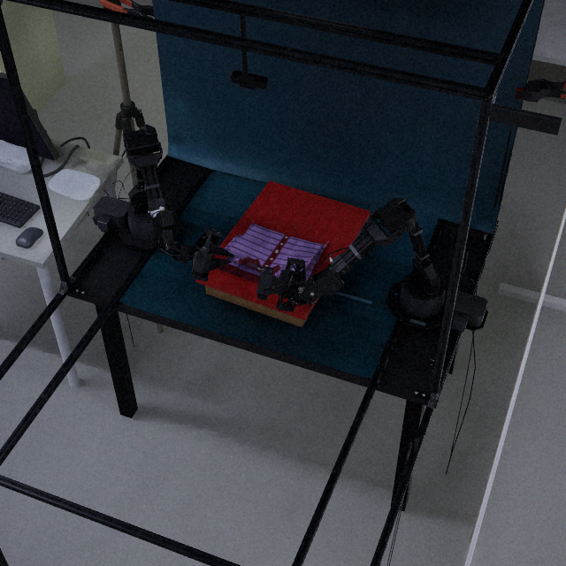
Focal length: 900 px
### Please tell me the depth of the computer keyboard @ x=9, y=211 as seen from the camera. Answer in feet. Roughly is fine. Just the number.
10

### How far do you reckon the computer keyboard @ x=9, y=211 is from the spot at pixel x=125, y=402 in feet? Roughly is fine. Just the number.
3

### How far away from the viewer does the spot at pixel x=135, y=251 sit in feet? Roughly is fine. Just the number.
10

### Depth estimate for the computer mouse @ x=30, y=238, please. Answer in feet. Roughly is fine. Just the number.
10

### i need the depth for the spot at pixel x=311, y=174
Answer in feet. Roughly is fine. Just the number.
10

